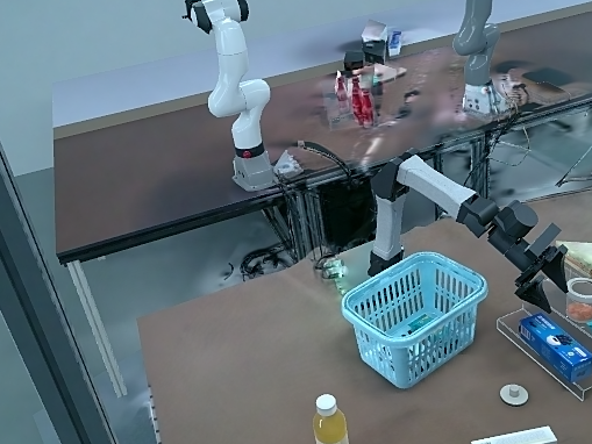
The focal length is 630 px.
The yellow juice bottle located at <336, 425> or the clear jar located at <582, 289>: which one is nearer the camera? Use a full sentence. Looking at the yellow juice bottle located at <336, 425> and the clear jar located at <582, 289>, what sits nearer the lens is the yellow juice bottle.
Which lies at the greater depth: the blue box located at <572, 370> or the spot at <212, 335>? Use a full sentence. Comparing the blue box located at <572, 370> with the spot at <212, 335>, the object at greater depth is the spot at <212, 335>.
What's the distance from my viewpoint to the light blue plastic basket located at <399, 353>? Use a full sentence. The camera is separated from the light blue plastic basket located at <399, 353> by 4.6 ft.
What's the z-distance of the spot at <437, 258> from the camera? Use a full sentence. As far as I can tell, the spot at <437, 258> is 5.3 ft from the camera.
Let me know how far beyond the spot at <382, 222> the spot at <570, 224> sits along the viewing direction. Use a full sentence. The spot at <570, 224> is more remote from the camera than the spot at <382, 222> by 1.1 ft.
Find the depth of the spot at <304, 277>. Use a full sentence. As far as I can tell, the spot at <304, 277> is 6.3 ft from the camera.
